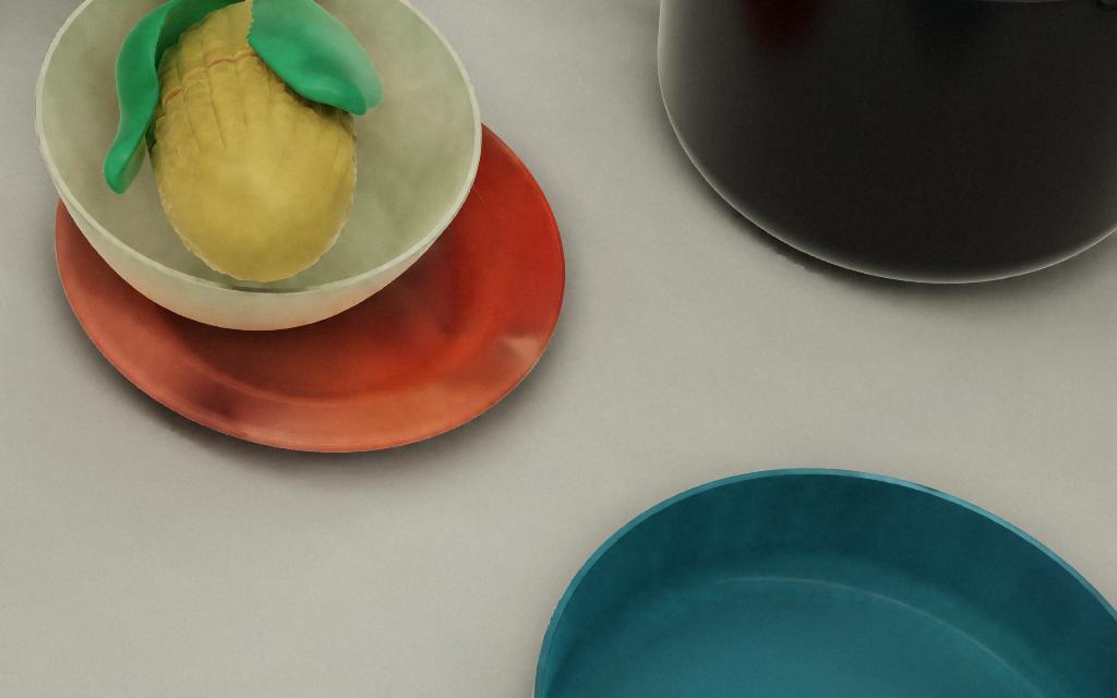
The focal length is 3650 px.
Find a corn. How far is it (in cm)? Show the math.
Position in the image: (269, 185)
Edges: (120, 121), (355, 149)
Size in pixels = sqrt((355 - 120)^2 + (149 - 121)^2) = 237 px
Physical size ≈ 4.4 cm
Depth = focal length * physical size / size in pixels = 3650 * 4.4 / 237 = 67.8 cm
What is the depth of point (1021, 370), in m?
0.72
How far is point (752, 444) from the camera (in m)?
0.69
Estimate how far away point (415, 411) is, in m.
0.67
